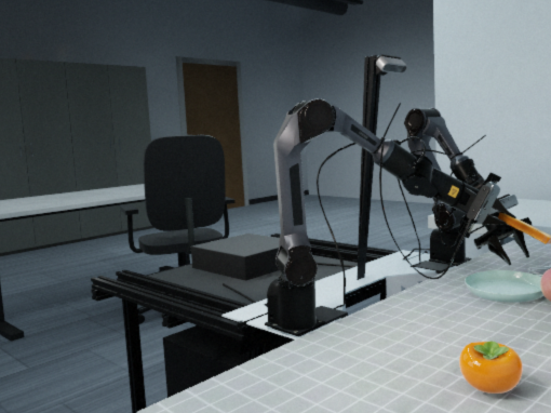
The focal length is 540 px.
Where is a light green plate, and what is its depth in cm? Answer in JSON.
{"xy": [526, 285], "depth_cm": 123.2}
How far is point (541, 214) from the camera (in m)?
2.00
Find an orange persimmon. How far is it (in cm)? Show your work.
Position in the image: (498, 374)
Edges: (460, 367), (522, 367)
Apparent size = 522 - 460 = 62 px
Actual size ≈ 8.5 cm
Depth = focal length × actual size / apparent size = 540 × 8.5 / 62 = 74.0 cm
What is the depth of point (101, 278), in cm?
150.7
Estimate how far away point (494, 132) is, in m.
2.46
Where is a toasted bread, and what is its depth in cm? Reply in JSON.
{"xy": [526, 228], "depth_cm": 111.3}
